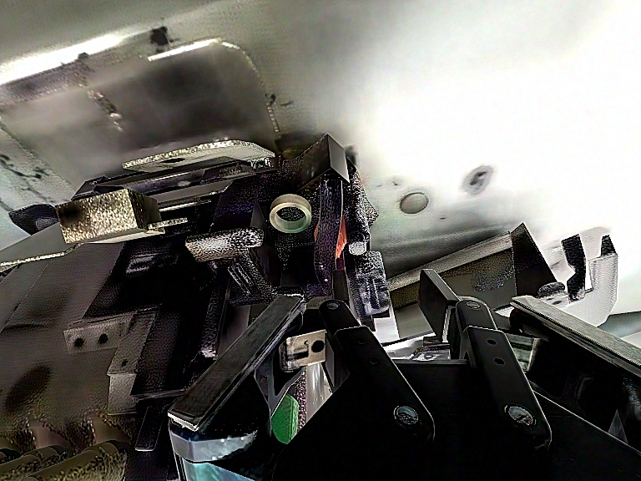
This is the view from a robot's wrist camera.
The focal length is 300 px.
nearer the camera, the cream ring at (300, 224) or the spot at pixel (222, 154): spot at pixel (222, 154)
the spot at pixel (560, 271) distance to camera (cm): 40
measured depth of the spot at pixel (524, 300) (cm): 12
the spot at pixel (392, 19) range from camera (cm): 19
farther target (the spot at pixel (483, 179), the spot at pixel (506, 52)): spot at pixel (483, 179)
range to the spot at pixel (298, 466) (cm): 6
